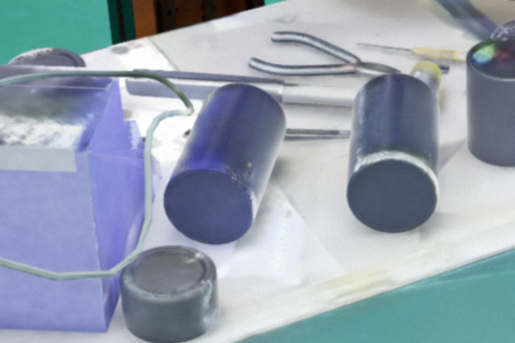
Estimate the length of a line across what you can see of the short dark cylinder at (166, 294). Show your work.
True size ~ 6.3 cm
Opposite edges: (121, 299), (218, 290)
Size in the image = sqrt((218 - 121)**2 + (299 - 290)**2) = 97 px
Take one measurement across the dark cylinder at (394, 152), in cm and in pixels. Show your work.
True size ~ 6.3 cm
Opposite edges: (349, 152), (438, 153)
Size in the image = sqrt((438 - 349)**2 + (153 - 152)**2) = 89 px
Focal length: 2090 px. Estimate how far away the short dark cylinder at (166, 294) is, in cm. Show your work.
Distance = focal length * true size / size in the image = 2090 * 6.3 / 97 = 135.7 cm
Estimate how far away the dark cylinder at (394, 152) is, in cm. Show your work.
Distance = focal length * true size / size in the image = 2090 * 6.3 / 89 = 147.9 cm
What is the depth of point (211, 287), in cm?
135.9
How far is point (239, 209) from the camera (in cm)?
143.9
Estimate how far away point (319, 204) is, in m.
1.499
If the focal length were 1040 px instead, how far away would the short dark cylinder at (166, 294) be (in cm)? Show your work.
Distance = focal length * true size / size in the image = 1040 * 6.3 / 97 = 67.5 cm
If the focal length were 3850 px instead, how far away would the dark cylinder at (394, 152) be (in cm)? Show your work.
Distance = focal length * true size / size in the image = 3850 * 6.3 / 89 = 272.5 cm
